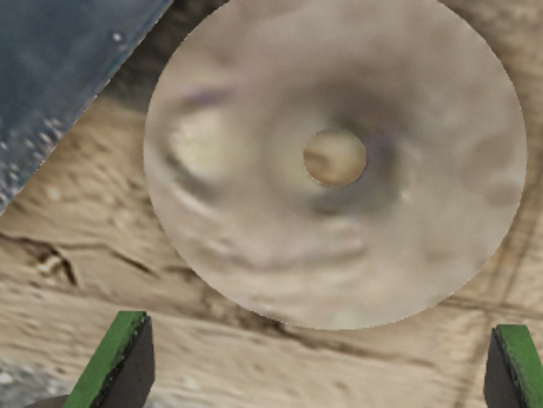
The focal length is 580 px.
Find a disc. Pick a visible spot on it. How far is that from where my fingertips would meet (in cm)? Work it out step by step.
Where the fingertips would meet: at (321, 320), depth ≈ 16.2 cm
Disc: at (466, 117), depth ≈ 14.4 cm
Ahead = object depth - fingertip depth = 14.4 - 16.2 = -1.8 cm
Right of the fingertips ≈ 3.6 cm
Down from the fingertips ≈ -5.5 cm
Total distance = √(ahead² + right² + down²) = √((-1.8)² + 3.6² + (-5.5)²) = 6.8 cm
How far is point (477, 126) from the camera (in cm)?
14.5
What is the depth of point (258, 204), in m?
0.164
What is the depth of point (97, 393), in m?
0.120
